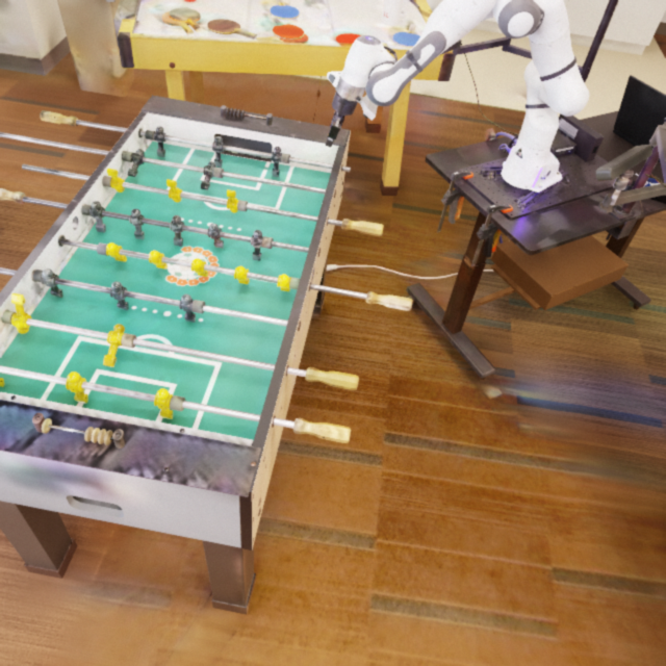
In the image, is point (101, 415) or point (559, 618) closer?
point (101, 415)

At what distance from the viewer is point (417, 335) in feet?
8.865

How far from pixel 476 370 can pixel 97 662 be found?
167.3cm

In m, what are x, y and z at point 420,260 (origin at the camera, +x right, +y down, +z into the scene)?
(0.443, -0.364, 3.046)

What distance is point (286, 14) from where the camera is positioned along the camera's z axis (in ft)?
9.939

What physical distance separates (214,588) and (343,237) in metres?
1.883

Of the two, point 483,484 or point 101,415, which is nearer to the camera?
point 101,415

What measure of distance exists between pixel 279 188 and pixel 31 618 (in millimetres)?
1542

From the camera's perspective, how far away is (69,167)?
3287mm

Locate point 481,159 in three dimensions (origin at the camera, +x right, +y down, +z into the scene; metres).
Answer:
(0.558, -0.652, 2.278)

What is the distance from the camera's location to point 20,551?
69.12 inches

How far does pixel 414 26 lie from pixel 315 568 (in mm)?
2602

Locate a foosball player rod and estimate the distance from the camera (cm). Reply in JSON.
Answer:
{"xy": [218, 141], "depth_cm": 204.9}

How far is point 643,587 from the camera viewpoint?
203.3 centimetres

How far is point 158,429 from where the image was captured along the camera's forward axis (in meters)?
1.275

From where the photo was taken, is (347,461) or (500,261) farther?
(500,261)

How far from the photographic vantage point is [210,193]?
202.2cm

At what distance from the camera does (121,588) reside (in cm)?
187.2
